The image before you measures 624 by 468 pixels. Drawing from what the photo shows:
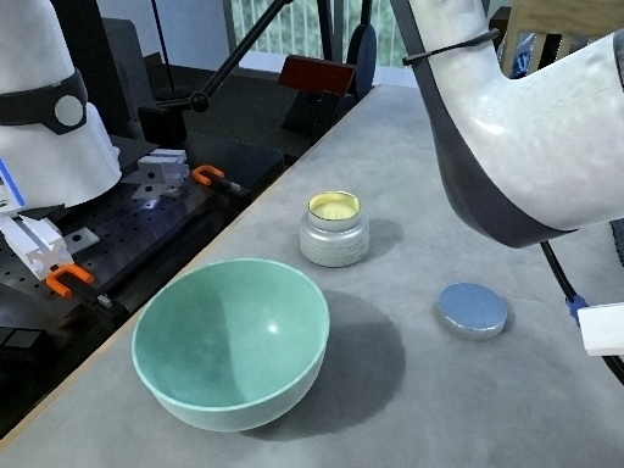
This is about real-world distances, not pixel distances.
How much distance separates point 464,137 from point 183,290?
26.2 centimetres

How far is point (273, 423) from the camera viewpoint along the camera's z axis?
34.6 centimetres

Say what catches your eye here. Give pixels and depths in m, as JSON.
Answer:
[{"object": "mint green bowl", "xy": [262, 358], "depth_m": 0.389}, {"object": "silver lid", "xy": [474, 307], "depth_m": 0.418}]

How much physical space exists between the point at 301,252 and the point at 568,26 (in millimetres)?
1007

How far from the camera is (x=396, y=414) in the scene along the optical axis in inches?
13.71

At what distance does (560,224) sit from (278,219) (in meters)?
0.37

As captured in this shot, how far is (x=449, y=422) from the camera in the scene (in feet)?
1.12

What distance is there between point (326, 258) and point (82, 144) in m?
0.33

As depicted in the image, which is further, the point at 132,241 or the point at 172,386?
the point at 132,241

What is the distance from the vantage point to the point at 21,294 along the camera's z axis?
0.48m

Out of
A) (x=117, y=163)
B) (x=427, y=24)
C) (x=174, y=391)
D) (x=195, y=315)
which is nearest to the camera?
(x=427, y=24)

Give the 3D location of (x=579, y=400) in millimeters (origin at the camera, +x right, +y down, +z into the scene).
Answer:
(218, 135, 354)

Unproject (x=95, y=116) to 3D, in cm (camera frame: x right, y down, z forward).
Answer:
(-28.4, -15.5, 57.2)

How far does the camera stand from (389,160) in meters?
0.69

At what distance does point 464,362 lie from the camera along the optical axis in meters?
0.39

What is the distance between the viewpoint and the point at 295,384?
292 millimetres

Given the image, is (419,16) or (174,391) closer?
(419,16)

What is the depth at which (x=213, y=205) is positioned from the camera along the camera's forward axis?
2.114 feet
